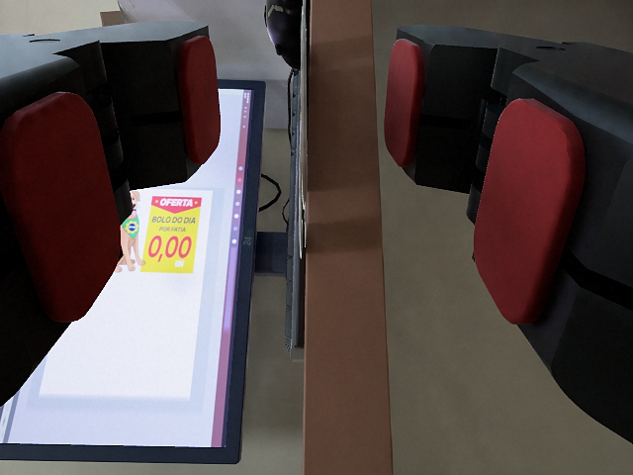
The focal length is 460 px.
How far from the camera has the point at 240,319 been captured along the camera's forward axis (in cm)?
60.8

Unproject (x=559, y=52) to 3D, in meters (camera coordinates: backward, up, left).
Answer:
(-0.094, 0.038, -0.049)

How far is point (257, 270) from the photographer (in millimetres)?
667

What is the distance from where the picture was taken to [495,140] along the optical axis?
8.3 centimetres

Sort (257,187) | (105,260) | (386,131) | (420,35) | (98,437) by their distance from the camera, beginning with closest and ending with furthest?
(105,260)
(420,35)
(386,131)
(98,437)
(257,187)

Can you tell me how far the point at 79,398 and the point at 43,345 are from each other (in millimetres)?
587

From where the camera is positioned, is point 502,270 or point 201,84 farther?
point 201,84

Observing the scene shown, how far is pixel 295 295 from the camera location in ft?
1.347

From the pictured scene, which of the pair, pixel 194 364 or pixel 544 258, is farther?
pixel 194 364

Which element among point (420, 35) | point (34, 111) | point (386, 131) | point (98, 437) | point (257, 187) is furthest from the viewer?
point (257, 187)

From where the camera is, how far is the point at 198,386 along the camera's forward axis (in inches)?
22.77

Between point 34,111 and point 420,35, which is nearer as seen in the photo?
point 34,111

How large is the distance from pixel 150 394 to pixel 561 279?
59.2 centimetres

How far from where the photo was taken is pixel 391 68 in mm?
144

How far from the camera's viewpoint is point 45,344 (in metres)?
0.071

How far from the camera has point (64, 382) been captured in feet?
1.887

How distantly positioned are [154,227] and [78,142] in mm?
607

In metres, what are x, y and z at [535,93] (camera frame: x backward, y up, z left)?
(-0.073, 0.023, -0.035)

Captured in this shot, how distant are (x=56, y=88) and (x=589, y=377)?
90 millimetres

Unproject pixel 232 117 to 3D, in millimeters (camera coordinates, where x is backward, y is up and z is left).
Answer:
(-721, 187, 130)

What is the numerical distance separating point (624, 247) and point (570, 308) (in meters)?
0.012

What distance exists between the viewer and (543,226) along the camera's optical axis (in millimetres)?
66

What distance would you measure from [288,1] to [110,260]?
34.6cm
